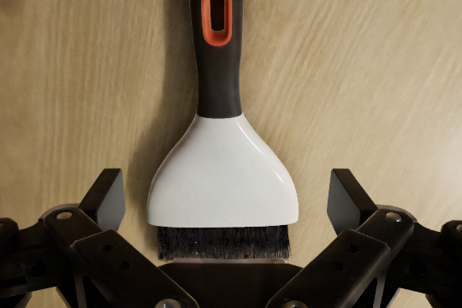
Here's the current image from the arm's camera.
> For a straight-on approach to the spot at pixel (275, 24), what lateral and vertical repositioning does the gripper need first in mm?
Correction is 39 millimetres to the right and 56 millimetres up.
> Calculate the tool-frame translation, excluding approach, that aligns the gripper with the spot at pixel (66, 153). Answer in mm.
To line the gripper up with the spot at pixel (66, 153) in its own frame, it should move 144 millimetres to the left and 60 millimetres down.
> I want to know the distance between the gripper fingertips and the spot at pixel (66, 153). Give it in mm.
238 millimetres.
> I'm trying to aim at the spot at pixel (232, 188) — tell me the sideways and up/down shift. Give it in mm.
The move is 8 millimetres to the right and 82 millimetres down.
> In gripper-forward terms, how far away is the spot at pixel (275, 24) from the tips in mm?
About 151 millimetres along the axis.
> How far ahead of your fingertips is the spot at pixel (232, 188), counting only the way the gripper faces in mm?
151 millimetres in the pointing direction.
